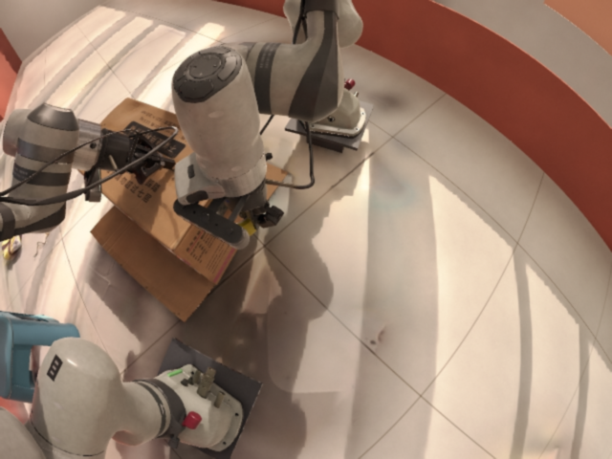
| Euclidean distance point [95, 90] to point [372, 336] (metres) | 1.97 |
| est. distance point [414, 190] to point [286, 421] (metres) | 0.77 |
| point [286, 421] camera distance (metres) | 0.56 |
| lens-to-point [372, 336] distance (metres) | 0.65 |
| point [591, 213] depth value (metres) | 0.74 |
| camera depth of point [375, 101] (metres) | 1.01 |
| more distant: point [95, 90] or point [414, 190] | point [95, 90] |
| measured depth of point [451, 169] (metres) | 0.86 |
